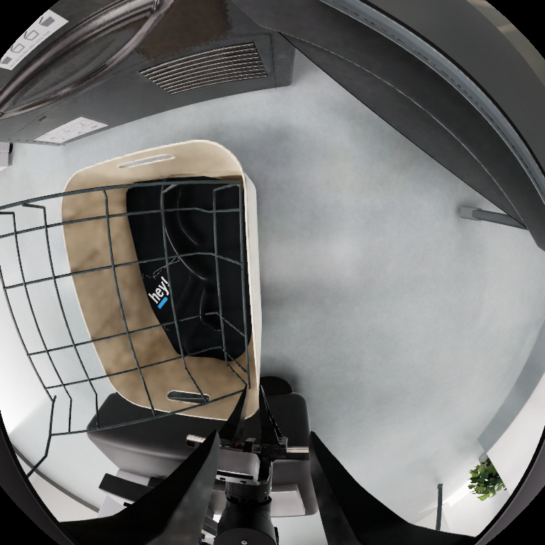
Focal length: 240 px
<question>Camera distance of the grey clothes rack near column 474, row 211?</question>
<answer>368mm</answer>
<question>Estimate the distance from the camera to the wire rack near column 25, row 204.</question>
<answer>133mm</answer>
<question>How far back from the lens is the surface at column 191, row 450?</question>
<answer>349mm</answer>
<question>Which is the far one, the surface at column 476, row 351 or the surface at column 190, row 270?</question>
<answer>the surface at column 476, row 351</answer>
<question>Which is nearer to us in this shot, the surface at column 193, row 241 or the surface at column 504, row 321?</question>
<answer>the surface at column 193, row 241</answer>
